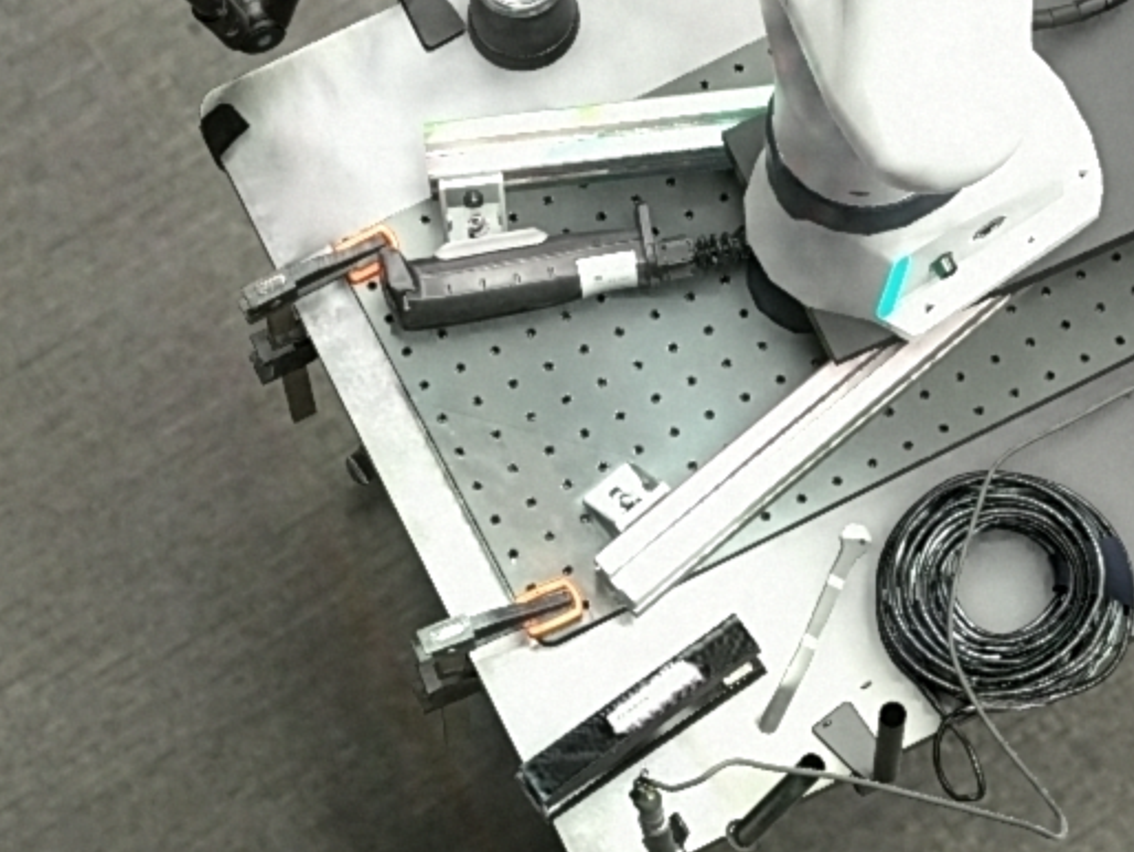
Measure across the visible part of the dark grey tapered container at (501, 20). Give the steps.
Real span ≈ 7.3 cm
Edge pixels: (470, 0), (577, 0)
Span in pixels = 577 - 470 = 107 px
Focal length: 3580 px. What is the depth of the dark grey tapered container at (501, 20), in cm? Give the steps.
Depth = focal length · real span / span in pixels = 3580 · 7.3 / 107 = 244.2 cm
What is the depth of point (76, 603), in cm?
308.7
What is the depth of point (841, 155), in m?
2.041
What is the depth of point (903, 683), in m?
2.235
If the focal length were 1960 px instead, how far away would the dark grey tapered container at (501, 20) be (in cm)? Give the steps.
Depth = focal length · real span / span in pixels = 1960 · 7.3 / 107 = 133.7 cm
